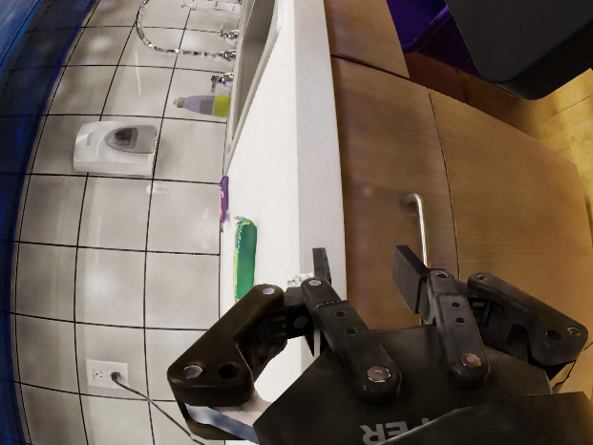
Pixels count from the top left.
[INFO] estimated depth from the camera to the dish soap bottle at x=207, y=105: 79.4 cm
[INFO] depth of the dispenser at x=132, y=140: 68.4 cm
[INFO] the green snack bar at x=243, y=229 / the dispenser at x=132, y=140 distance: 53.9 cm
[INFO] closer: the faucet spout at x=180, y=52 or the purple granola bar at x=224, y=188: the purple granola bar
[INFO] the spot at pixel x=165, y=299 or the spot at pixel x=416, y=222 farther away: the spot at pixel x=165, y=299
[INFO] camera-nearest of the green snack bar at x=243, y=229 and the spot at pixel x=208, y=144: the green snack bar at x=243, y=229
